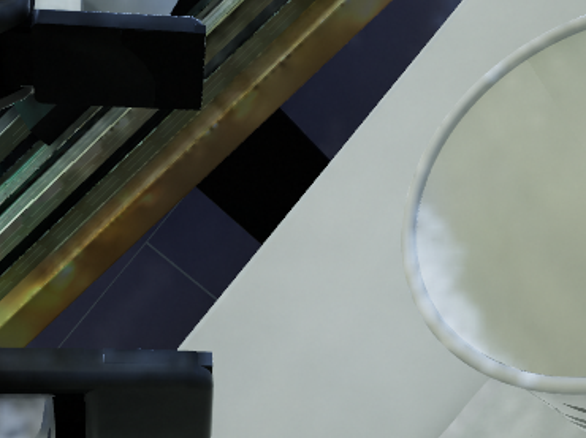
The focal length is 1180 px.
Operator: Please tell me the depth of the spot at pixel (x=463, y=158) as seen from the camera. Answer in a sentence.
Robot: From where the picture was taken, the spot at pixel (x=463, y=158) is about 25.9 cm away.
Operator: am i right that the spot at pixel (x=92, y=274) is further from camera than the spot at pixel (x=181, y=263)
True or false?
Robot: False
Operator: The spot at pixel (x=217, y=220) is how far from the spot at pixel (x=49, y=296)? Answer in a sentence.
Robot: The distance from the spot at pixel (x=49, y=296) to the spot at pixel (x=217, y=220) is 107.1 cm.
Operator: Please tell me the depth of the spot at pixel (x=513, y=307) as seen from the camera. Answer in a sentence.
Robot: The camera is separated from the spot at pixel (x=513, y=307) by 27.1 cm.
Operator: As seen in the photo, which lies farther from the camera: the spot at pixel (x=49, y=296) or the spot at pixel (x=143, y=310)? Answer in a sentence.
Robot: In this photo, of the spot at pixel (x=49, y=296) and the spot at pixel (x=143, y=310), the more distant one is the spot at pixel (x=143, y=310).
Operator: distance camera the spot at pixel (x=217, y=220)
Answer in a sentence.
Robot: Relative to the camera, the spot at pixel (x=217, y=220) sits at a depth of 180.3 cm.
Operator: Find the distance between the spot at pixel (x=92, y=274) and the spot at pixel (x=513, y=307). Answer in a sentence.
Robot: The distance separating the spot at pixel (x=92, y=274) and the spot at pixel (x=513, y=307) is roughly 50.0 cm.
